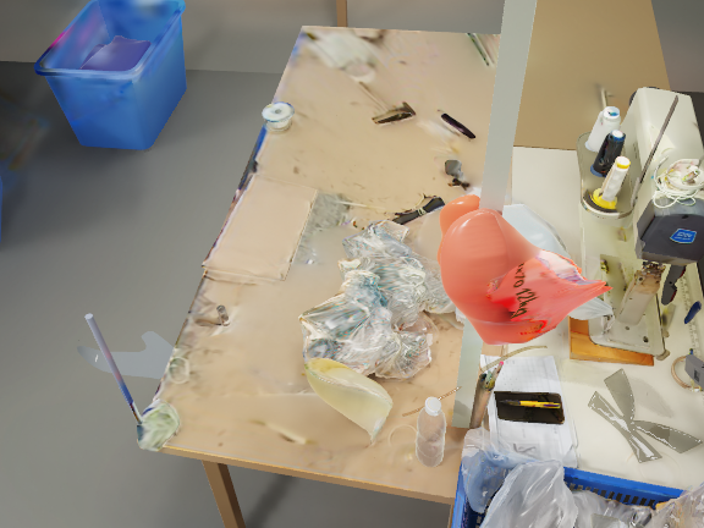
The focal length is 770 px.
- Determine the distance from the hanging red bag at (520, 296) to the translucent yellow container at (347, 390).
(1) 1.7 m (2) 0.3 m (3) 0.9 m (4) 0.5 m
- 4
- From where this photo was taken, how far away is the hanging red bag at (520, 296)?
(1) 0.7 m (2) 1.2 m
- 2
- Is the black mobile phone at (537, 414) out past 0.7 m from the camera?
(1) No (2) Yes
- 2
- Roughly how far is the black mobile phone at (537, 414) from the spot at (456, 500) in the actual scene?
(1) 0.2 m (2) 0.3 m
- 2
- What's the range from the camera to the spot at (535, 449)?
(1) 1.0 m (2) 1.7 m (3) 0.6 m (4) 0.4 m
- 2
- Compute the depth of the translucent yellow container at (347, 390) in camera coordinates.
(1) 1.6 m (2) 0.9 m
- 1
